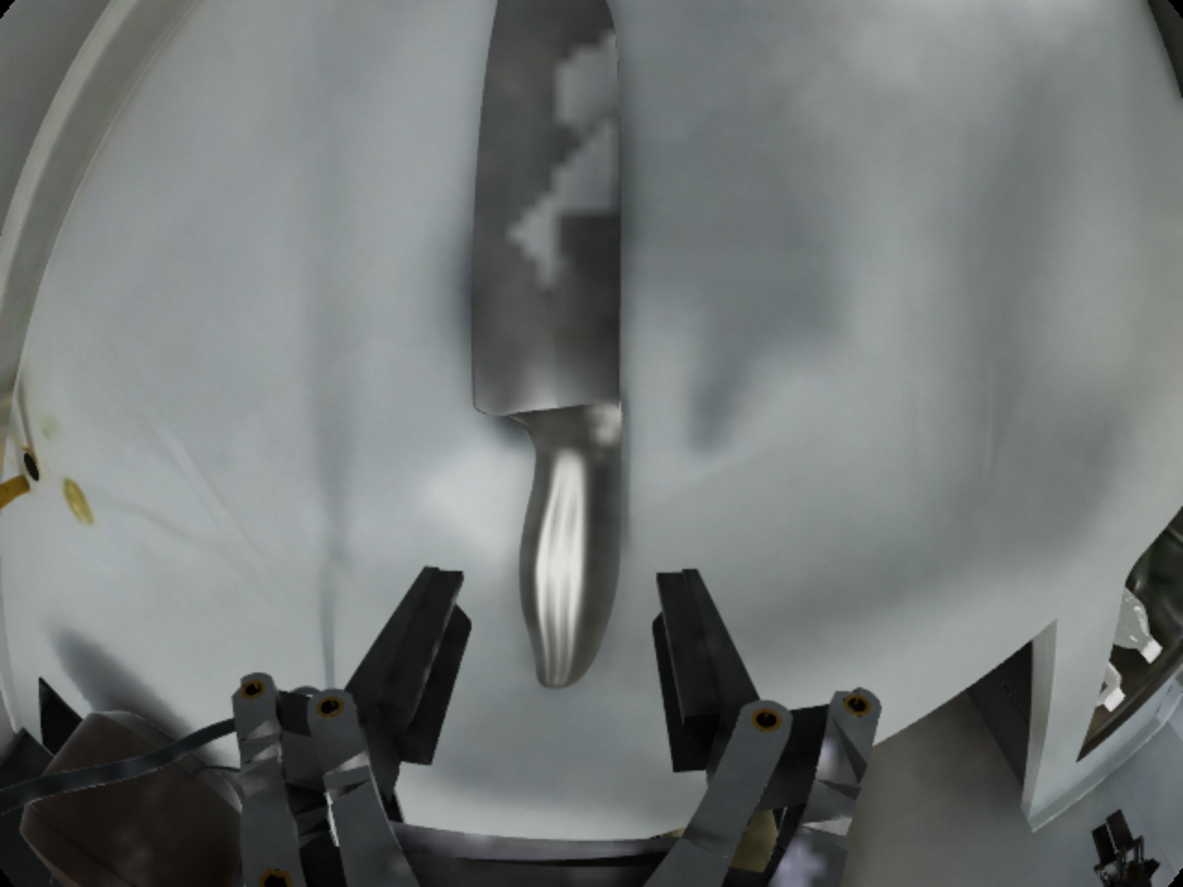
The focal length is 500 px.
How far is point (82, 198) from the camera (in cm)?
12.9
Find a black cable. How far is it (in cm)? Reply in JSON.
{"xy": [185, 747], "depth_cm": 9.2}
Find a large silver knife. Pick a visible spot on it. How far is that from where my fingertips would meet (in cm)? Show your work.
Where the fingertips would meet: at (560, 593), depth ~ 14.8 cm
Large silver knife: at (533, 180), depth ~ 13.9 cm
Forward = object depth - fingertip depth = 13.9 - 14.8 = -0.9 cm
Right of the fingertips ~ -0.9 cm
Down from the fingertips ~ -12.7 cm
Straight-line distance = sqrt(forward**2 + right**2 + down**2) = sqrt((-0.9)**2 + (-0.9)**2 + (-12.7)**2) = 12.8 cm
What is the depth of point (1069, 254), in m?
0.143
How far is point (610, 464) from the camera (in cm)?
17.1
